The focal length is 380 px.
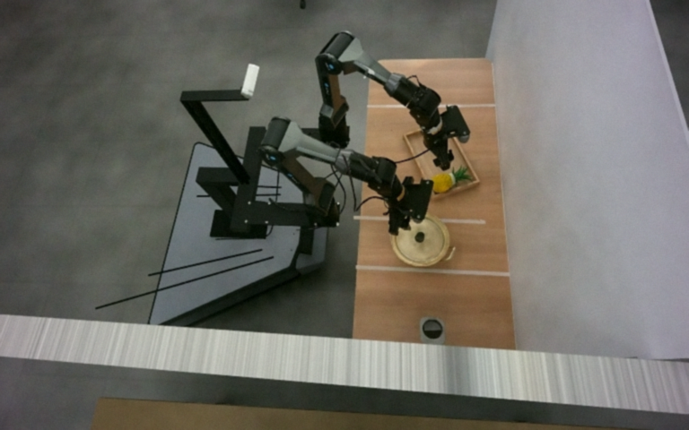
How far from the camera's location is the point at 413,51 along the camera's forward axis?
8.029 feet

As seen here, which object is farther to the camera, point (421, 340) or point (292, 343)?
point (421, 340)

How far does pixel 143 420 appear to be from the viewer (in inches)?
41.79

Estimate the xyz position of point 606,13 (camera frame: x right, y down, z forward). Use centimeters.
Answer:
(38.7, -29.7, 56.4)

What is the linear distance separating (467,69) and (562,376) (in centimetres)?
124.2

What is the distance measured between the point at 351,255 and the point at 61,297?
153.6 cm

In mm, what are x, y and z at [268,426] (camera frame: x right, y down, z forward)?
(-204, 570, 1028)

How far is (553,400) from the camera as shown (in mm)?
433

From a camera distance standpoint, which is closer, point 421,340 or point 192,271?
point 421,340

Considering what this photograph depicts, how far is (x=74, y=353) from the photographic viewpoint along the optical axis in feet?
1.66

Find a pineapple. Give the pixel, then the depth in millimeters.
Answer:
[440, 185], 1182 millimeters

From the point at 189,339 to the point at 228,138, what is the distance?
1.98m

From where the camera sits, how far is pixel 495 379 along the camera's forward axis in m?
0.45

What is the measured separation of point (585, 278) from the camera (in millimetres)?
625

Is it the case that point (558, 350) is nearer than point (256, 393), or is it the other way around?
point (558, 350)

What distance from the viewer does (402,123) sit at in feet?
4.45

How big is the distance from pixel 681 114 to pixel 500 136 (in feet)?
2.94

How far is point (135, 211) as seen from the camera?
2.17m
